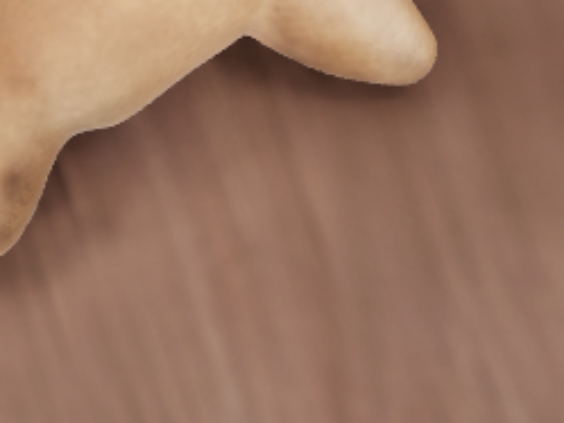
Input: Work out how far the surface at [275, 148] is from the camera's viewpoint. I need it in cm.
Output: 77 centimeters.
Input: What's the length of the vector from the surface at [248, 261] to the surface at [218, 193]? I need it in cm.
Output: 1 centimeter.
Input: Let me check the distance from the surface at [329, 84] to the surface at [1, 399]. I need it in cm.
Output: 7 centimeters.
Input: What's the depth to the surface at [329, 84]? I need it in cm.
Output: 78 centimeters.
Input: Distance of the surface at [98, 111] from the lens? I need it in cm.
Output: 76 centimeters.
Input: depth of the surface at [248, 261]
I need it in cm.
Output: 77 centimeters.
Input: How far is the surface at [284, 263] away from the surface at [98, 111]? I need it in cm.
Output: 4 centimeters.
